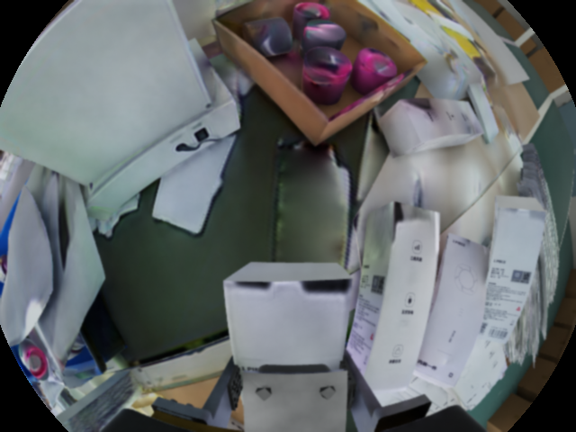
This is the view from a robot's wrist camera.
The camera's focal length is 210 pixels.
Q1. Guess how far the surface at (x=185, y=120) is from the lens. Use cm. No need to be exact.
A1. The surface at (x=185, y=120) sits about 20 cm away.

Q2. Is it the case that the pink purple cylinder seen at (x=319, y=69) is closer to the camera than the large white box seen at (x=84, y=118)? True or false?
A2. false

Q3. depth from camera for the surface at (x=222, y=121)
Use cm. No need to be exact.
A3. The surface at (x=222, y=121) sits about 23 cm away.

